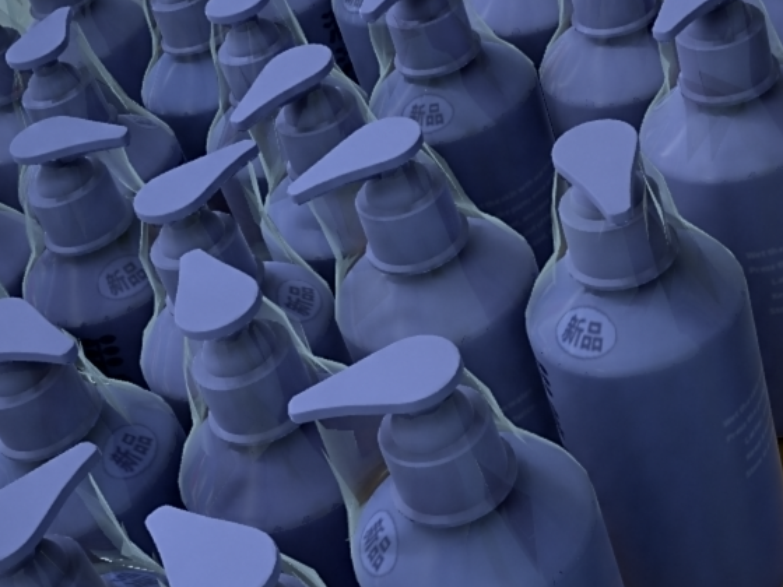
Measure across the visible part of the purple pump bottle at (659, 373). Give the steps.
Physical size ≈ 7.8 cm
Endpoints: (551, 408), (757, 342)
Size in pixels = √((757 − 551)² + (408 − 342)²) = 216 px
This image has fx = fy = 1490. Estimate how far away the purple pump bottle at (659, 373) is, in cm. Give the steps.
Depth = focal length × physical size ÷ size in pixels = 1490 × 7.8 ÷ 216 = 53.8 cm
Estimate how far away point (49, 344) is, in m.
0.499
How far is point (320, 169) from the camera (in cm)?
53.7
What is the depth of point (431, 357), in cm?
43.9
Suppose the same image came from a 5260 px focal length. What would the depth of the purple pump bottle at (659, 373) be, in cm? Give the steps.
Depth = focal length × physical size ÷ size in pixels = 5260 × 7.8 ÷ 216 = 189.9 cm
